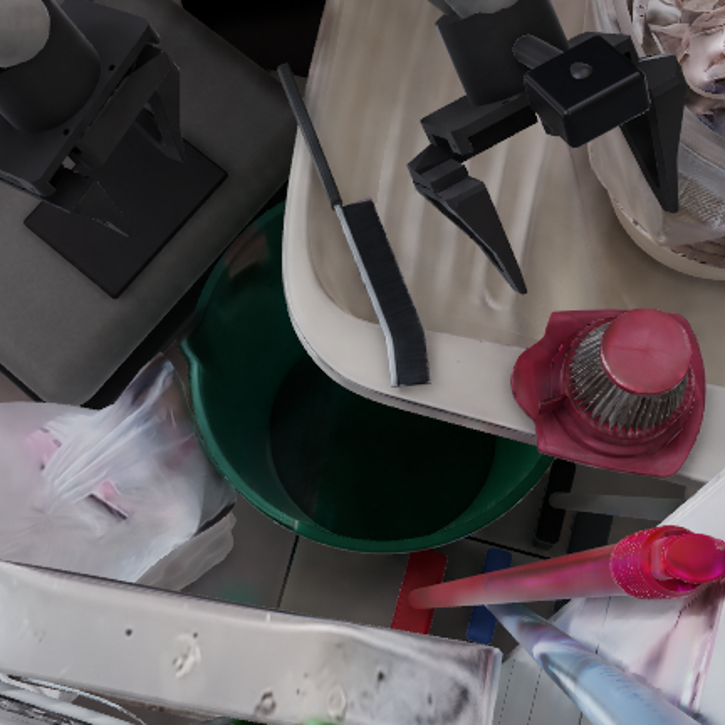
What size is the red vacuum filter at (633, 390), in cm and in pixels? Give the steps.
True size ≈ 11.4 cm
Endpoints: (512, 373), (704, 400)
Apparent size = √((704 − 512)² + (400 − 373)²) = 194 px
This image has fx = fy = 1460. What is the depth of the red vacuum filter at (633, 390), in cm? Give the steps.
Depth = focal length × true size ÷ apparent size = 1460 × 11.4 ÷ 194 = 85.8 cm
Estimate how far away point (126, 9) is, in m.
1.777
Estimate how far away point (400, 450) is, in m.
1.792
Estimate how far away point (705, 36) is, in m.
0.894
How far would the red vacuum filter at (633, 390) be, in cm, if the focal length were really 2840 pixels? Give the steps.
Depth = focal length × true size ÷ apparent size = 2840 × 11.4 ÷ 194 = 166.9 cm
